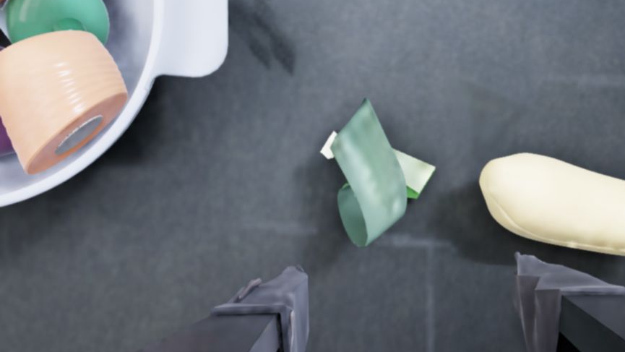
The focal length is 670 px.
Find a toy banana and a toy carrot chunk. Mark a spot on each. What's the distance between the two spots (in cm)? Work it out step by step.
Toy banana: pixel (595, 224), depth: about 25.7 cm
Toy carrot chunk: pixel (43, 76), depth: about 17.8 cm
Gap across the image: about 17.7 cm
Depth gap = 25.7 - 17.8 = 7.9 cm
Total distance = sqrt(gap across the image^2 + depth gap^2) = sqrt(17.7^2 + 7.9^2) = 19.4 cm
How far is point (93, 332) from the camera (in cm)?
25.2
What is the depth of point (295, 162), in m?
0.26
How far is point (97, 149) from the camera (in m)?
0.19
